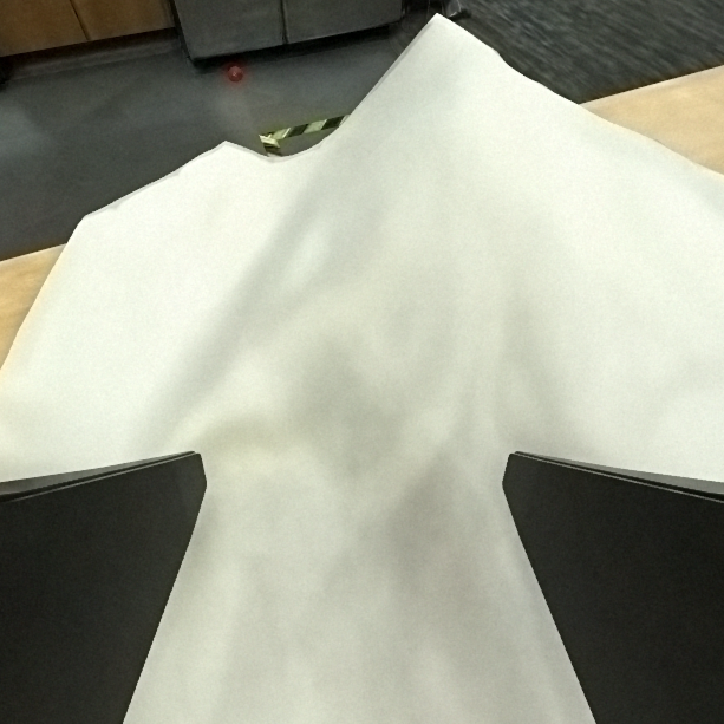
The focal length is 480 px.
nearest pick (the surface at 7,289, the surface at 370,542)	surface at 370,542
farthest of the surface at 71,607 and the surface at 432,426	surface at 432,426
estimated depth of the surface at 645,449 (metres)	0.142
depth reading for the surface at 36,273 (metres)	0.210
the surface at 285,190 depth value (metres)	0.211
